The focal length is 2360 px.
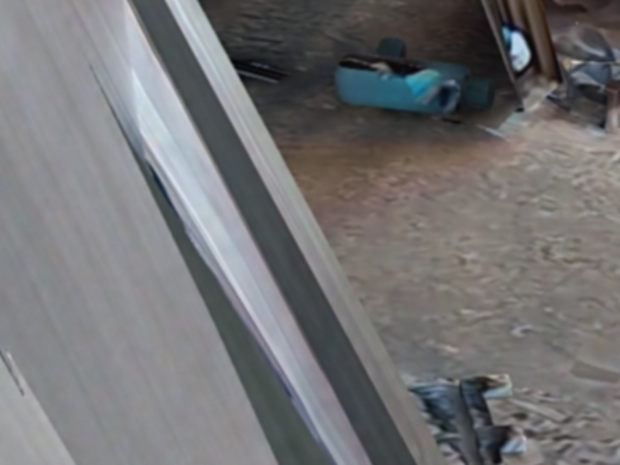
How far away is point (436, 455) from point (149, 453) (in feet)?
2.56

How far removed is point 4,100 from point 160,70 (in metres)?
0.48

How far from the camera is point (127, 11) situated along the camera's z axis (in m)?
1.55

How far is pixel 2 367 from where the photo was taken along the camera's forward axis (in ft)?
3.46

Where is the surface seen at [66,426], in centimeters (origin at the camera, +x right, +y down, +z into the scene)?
(-11.1, 8.8, 108.8)

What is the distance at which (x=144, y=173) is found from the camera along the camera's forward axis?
4.797ft

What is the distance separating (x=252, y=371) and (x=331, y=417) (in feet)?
0.39

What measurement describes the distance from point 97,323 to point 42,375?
0.194 feet

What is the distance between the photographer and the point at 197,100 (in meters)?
1.67

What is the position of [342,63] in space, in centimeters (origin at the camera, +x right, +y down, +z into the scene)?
(3.9, -20.3, 283.7)

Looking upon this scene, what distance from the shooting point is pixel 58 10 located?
116.7 cm

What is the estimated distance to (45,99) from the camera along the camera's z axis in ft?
3.73

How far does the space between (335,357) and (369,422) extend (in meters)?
0.06

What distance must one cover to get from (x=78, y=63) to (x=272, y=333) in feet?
1.40

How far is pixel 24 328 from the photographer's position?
1076 millimetres

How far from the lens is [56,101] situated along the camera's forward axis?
114.6 cm

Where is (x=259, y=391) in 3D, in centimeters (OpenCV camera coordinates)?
(-3.3, 10.3, 153.7)

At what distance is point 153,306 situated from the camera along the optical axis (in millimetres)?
1182
